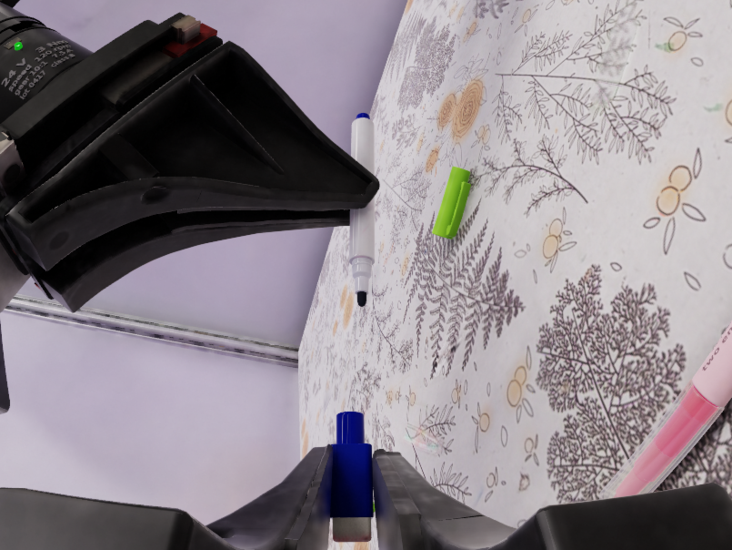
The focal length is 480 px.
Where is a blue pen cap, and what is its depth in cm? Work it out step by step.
Location: (353, 453)
Edges: (351, 411), (351, 541)
Span in the image = 541 - 411 = 130 px
Real span: about 4.0 cm
Depth = focal length * real span / span in the image = 480 * 4.0 / 130 = 14.8 cm
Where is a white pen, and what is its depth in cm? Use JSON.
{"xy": [359, 265], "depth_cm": 16.4}
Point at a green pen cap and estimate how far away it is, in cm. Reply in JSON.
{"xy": [449, 227], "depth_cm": 26.5}
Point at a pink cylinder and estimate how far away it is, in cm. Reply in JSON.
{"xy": [633, 478], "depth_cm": 10.5}
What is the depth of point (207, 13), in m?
0.524
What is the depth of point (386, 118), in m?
0.507
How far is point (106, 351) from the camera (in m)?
0.721
